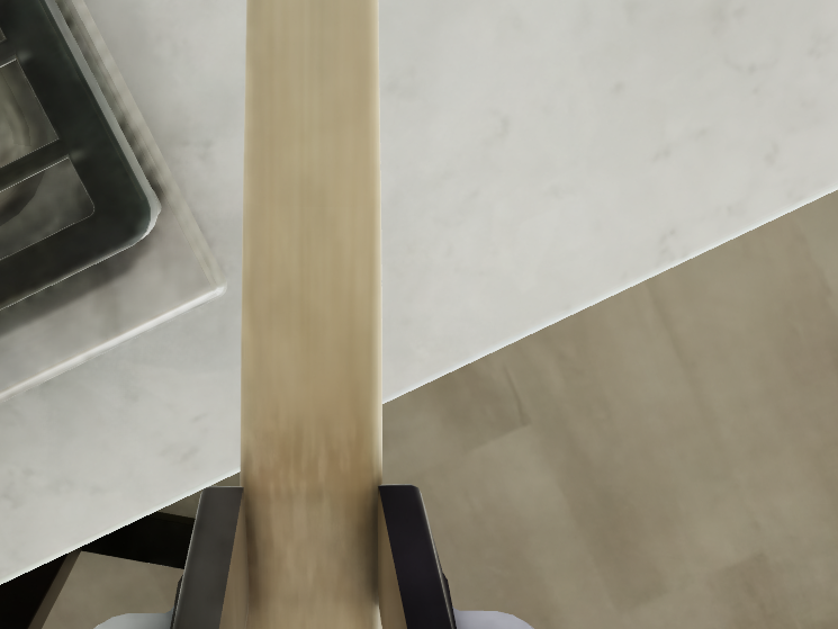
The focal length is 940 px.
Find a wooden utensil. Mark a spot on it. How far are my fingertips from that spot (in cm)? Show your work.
Where the fingertips would meet: at (311, 533), depth ≈ 16.2 cm
Wooden utensil: at (313, 50), depth ≈ 14.4 cm
Ahead = object depth - fingertip depth = 14.4 - 16.2 = -1.8 cm
Right of the fingertips ≈ 0.1 cm
Down from the fingertips ≈ -7.9 cm
Straight-line distance = √(ahead² + right² + down²) = √((-1.8)² + 0.1² + (-7.9)²) = 8.1 cm
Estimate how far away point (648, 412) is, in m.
1.354
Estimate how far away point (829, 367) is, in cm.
134.4
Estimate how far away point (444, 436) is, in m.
1.358
